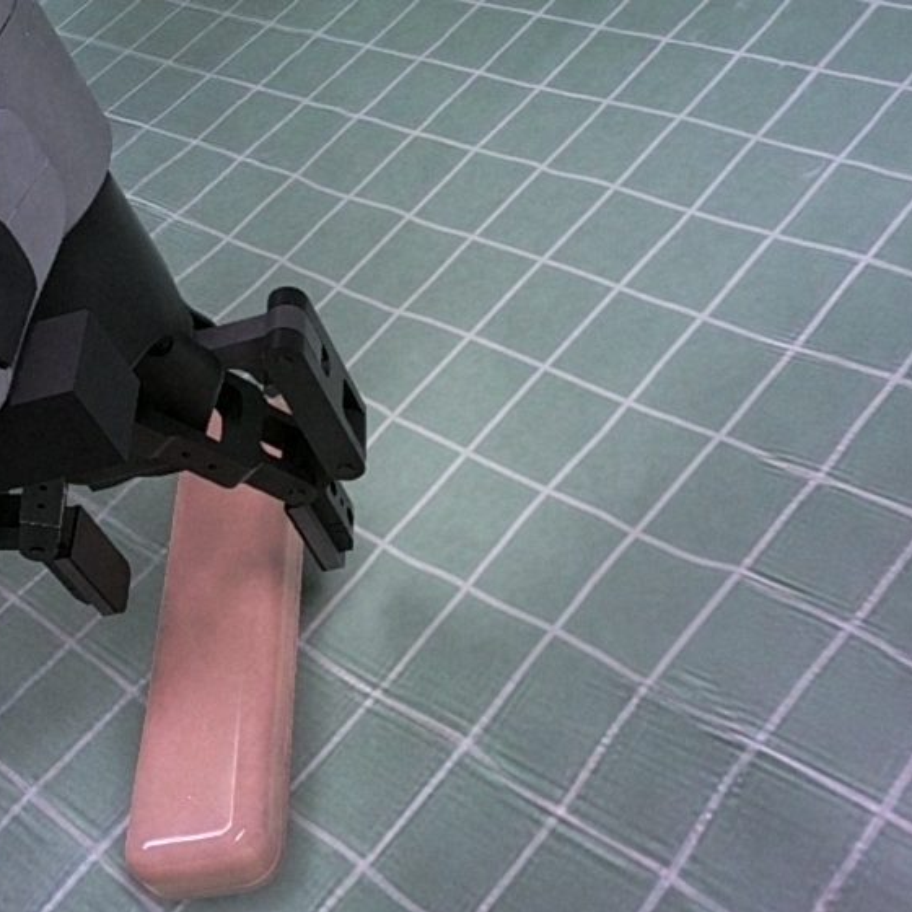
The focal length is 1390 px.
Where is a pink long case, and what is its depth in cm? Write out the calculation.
Position in the image: (236, 751)
Opposite edges: (150, 679), (287, 699)
Span in the image = √((287 − 150)² + (699 − 679)²) = 138 px
Physical span ≈ 4.6 cm
Depth = focal length × physical span / span in the image = 1390 × 4.6 / 138 = 46.3 cm
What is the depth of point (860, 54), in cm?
58.8
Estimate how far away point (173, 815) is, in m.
0.418
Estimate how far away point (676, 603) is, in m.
0.436
